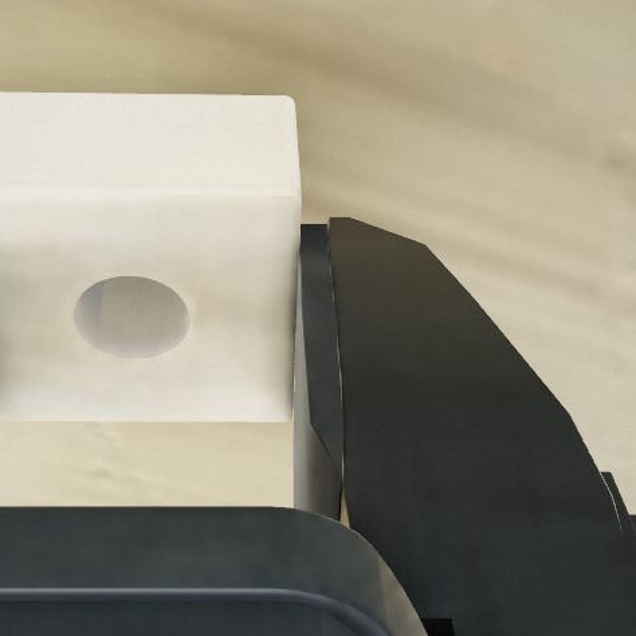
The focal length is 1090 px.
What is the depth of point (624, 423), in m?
0.162
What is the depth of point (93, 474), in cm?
17.1
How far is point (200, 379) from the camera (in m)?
0.103
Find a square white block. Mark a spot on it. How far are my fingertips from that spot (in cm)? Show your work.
Where the fingertips would meet: at (137, 314), depth ≈ 10.4 cm
Square white block: at (98, 265), depth ≈ 9.3 cm
Ahead = object depth - fingertip depth = 9.3 - 10.4 = -1.1 cm
Right of the fingertips ≈ -0.2 cm
Down from the fingertips ≈ -0.5 cm
Distance = √(ahead² + right² + down²) = √((-1.1)² + (-0.2)² + (-0.5)²) = 1.2 cm
